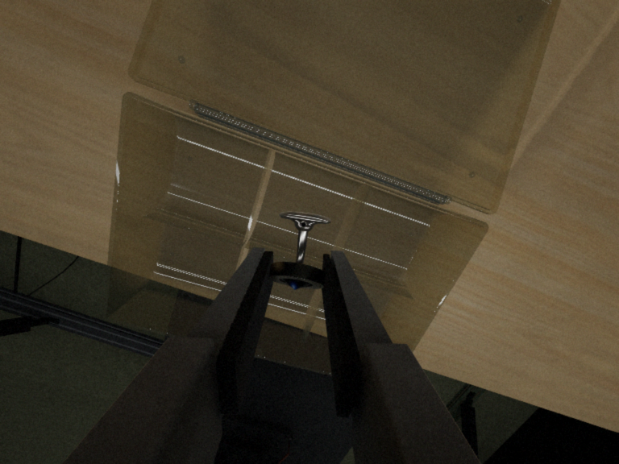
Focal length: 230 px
Estimate the distance between the camera and pixel (584, 145).

~150 mm

Estimate the distance between the camera and pixel (557, 27).

~129 mm

Estimate the distance between the camera and pixel (471, 271).

~177 mm

Estimate the distance between the camera and pixel (81, 155).

~144 mm

Estimate the distance between the camera and pixel (90, 360).

~953 mm

Estimate the distance between the camera and pixel (469, 381).

~214 mm

